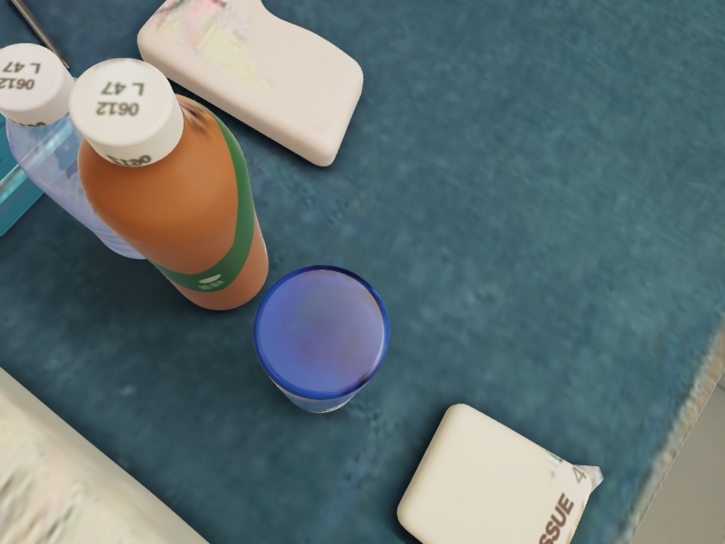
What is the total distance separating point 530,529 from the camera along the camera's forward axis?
31.0 cm

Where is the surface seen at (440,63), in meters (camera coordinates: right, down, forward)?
(0.061, -0.164, 0.424)

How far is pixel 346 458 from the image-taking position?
13.10 inches

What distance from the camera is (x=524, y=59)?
432mm

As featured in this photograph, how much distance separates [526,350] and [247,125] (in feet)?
0.828

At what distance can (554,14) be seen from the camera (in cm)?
44.8

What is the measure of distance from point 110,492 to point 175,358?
0.093 meters

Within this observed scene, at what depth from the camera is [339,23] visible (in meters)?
0.427

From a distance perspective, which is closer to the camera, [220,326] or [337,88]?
[220,326]

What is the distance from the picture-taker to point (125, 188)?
188mm

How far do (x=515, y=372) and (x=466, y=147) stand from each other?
16.7 cm

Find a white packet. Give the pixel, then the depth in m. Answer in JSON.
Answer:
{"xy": [467, 503], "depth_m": 0.310}

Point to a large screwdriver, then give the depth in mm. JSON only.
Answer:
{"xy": [44, 38], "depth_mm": 391}

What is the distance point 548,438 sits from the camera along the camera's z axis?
0.347m

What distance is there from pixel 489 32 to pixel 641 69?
128 millimetres

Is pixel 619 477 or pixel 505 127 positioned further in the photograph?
pixel 505 127

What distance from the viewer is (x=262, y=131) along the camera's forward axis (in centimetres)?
38.1

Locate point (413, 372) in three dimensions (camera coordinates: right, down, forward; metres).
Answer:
(0.033, 0.066, 0.352)

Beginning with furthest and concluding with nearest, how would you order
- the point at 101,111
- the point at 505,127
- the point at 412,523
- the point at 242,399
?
1. the point at 505,127
2. the point at 242,399
3. the point at 412,523
4. the point at 101,111
